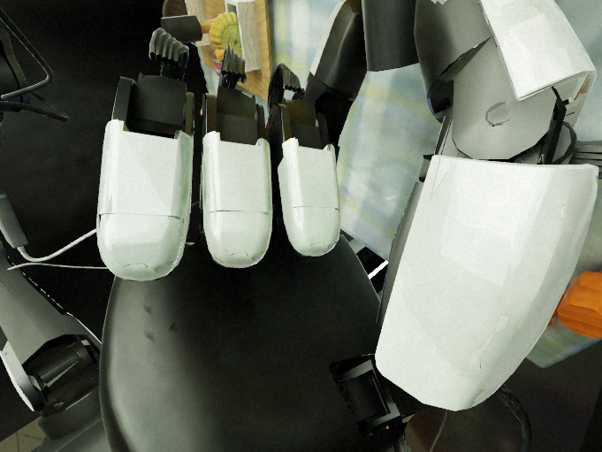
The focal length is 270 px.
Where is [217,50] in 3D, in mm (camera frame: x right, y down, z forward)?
(-76, -162, 254)

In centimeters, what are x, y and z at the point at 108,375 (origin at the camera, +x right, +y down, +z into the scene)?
(-4.4, 3.5, 6.3)

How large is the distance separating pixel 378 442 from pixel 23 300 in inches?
21.87

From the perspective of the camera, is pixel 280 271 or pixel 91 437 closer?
pixel 280 271

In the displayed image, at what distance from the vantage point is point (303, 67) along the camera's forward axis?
0.241 meters

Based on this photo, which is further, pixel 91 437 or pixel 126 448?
pixel 91 437

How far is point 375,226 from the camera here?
26.6 cm

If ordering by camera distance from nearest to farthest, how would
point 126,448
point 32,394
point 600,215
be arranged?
point 126,448
point 600,215
point 32,394

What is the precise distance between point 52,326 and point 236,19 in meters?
0.489

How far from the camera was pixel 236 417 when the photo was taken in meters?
0.061

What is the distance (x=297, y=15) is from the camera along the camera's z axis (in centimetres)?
22.0

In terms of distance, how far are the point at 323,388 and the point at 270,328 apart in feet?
0.071

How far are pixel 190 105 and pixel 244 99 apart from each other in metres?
0.018

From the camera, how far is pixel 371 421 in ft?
0.236

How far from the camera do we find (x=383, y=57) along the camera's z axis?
0.271ft

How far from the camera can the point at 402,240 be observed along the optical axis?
0.055 metres

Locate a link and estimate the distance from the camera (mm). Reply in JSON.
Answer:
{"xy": [590, 310], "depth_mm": 120}

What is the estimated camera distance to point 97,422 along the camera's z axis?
36.5cm
